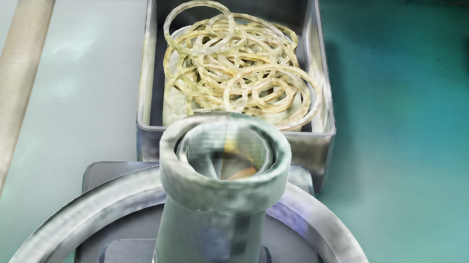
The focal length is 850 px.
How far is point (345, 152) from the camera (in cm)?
28.7
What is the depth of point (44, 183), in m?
0.263
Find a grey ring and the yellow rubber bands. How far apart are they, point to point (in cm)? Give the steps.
Grey ring: at (83, 222), depth ≈ 22.2 cm
Yellow rubber bands: at (224, 71), depth ≈ 27.2 cm
Difference in the image plane ≈ 5.6 cm
Depth difference = 27.2 − 22.2 = 5.0 cm
Straight-line distance = √(difference in the image plane² + depth difference²) = √(5.6² + 5.0²) = 7.5 cm
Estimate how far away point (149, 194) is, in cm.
23.4
